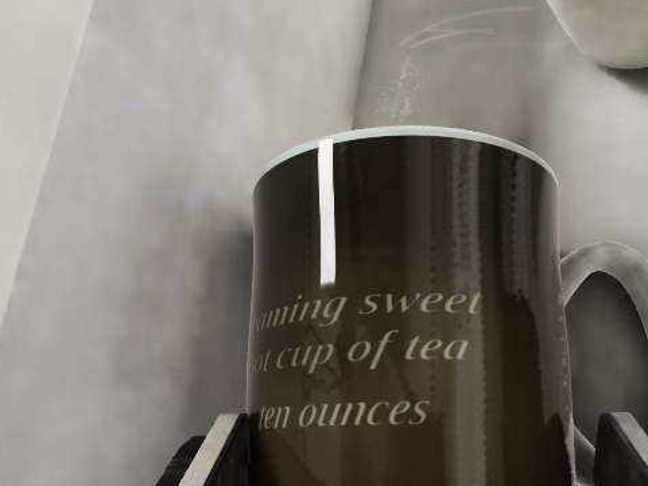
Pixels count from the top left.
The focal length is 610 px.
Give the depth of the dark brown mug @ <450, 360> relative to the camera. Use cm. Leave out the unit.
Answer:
12.3
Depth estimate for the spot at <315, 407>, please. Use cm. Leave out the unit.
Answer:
12.7
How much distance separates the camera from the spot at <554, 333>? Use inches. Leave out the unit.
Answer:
5.4
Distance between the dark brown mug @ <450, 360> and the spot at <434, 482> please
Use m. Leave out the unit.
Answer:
0.025
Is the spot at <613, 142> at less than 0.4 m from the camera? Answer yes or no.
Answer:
yes
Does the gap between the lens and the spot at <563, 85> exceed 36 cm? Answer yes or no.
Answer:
no
